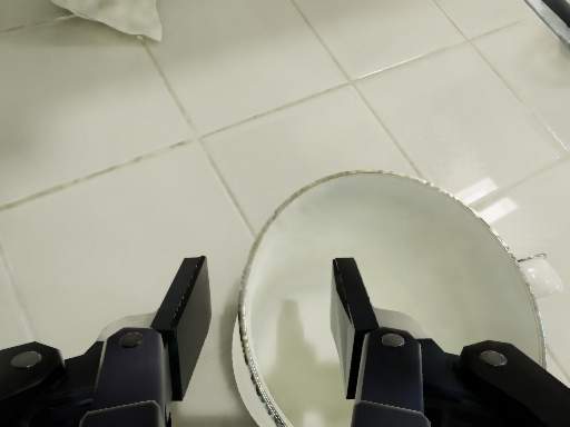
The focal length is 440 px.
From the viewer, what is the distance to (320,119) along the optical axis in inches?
10.75

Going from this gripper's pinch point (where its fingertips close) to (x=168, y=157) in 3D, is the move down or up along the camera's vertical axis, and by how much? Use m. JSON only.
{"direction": "up", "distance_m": 0.053}

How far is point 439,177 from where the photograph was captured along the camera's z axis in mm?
271

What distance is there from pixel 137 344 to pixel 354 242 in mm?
115

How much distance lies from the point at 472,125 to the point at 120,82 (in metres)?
0.226

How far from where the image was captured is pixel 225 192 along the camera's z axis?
0.240 metres

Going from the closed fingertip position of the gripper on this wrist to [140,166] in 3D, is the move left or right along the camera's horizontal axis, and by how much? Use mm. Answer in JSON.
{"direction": "left", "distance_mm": 73}

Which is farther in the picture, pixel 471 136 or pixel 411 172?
pixel 471 136

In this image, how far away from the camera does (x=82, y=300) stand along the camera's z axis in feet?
0.666

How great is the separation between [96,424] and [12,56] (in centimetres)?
25.5

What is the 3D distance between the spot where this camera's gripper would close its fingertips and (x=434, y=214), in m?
0.061

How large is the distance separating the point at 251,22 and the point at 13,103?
0.503 feet

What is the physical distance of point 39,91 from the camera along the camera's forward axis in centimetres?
24.4

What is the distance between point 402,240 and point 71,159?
17.3 cm

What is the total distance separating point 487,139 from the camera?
292 millimetres

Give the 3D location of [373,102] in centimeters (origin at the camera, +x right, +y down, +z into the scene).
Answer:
(5.8, -7.2, 28.7)

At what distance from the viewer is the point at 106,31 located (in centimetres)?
27.0

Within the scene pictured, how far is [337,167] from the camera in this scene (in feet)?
0.854

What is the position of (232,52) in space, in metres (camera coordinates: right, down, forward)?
(-0.034, -0.103, 0.282)

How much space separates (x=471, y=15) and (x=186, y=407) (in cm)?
34.1

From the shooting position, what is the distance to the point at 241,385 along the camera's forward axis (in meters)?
0.159

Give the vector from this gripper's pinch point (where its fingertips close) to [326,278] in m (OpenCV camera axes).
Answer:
(0.025, 0.010, 0.080)

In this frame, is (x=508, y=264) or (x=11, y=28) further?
(x=11, y=28)

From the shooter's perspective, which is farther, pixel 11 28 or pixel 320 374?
pixel 11 28

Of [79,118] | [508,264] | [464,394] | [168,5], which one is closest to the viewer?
[464,394]

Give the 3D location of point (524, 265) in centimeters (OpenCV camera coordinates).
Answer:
(8.1, 1.7, 14.8)

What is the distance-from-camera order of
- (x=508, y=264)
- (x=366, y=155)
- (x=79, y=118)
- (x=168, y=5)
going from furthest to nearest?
(x=168, y=5), (x=366, y=155), (x=79, y=118), (x=508, y=264)
